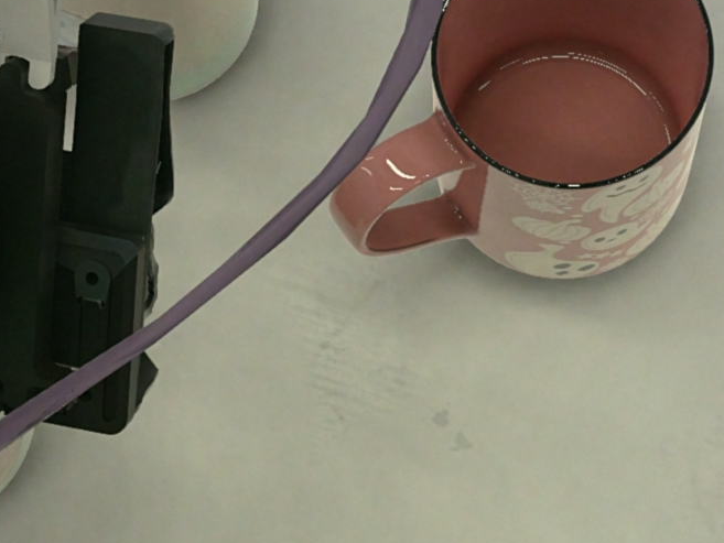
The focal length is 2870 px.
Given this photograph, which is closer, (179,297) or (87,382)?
(87,382)

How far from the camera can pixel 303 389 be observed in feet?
3.239

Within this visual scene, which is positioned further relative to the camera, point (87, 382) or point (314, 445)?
point (314, 445)

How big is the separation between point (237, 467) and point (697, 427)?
0.157m

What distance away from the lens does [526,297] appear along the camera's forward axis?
991mm

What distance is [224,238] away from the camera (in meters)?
1.003

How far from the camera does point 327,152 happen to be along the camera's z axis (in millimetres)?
1009

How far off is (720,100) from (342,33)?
136mm

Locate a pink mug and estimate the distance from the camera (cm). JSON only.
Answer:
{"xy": [593, 173], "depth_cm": 99.1}

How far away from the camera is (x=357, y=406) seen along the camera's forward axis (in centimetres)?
98.4

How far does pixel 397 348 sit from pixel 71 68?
0.346 metres

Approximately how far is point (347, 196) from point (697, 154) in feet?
0.532

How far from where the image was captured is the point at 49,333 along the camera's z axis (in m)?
0.680

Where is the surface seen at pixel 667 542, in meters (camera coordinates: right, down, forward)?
(0.103, 0.091, 0.966)

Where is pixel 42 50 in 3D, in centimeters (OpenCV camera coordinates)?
(-7.2, -5.0, 65.0)

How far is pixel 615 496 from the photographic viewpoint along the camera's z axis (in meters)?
0.972

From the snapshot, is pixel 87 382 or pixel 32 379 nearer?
pixel 87 382

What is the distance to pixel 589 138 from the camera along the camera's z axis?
99.5 cm
